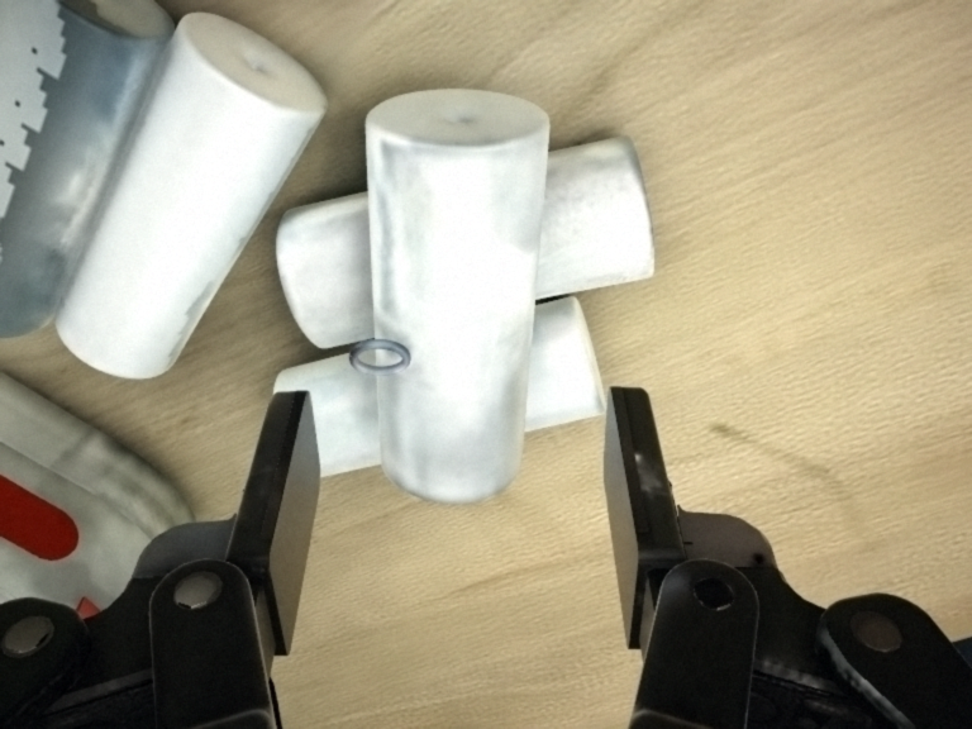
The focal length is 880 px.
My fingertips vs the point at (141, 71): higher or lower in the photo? lower
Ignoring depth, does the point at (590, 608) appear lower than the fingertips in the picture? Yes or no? yes
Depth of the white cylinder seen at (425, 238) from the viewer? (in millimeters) 154 mm
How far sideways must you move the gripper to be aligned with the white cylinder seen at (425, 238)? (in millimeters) 7 mm to the left
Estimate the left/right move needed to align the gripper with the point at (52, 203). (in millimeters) 84 mm to the left
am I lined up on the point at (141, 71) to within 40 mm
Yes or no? no
